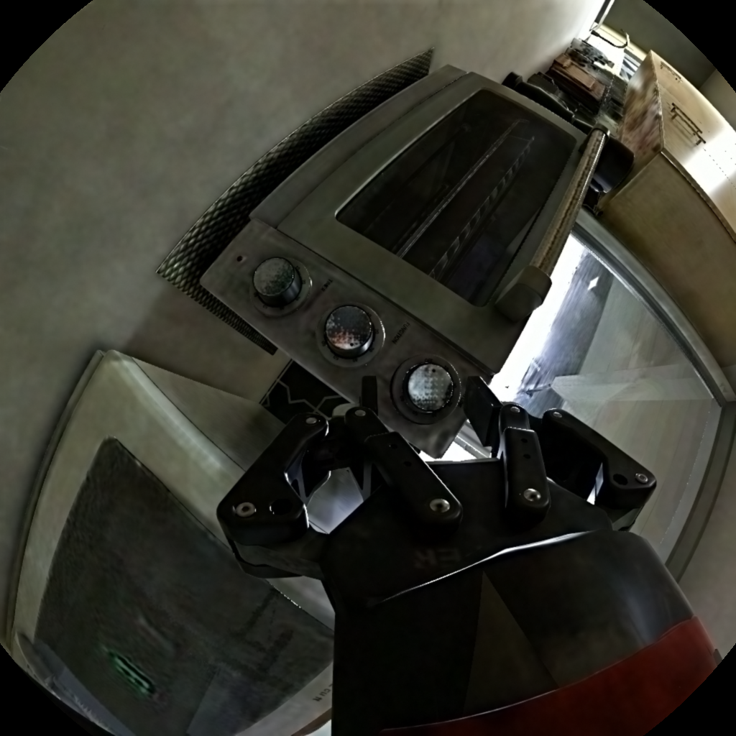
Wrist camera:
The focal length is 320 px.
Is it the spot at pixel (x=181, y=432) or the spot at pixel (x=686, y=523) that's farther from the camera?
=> spot at pixel (x=686, y=523)
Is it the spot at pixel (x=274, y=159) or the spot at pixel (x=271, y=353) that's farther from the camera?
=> spot at pixel (x=271, y=353)
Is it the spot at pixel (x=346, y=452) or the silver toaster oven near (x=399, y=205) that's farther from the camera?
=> silver toaster oven near (x=399, y=205)
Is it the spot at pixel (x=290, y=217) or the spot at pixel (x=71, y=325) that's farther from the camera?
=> spot at pixel (x=290, y=217)
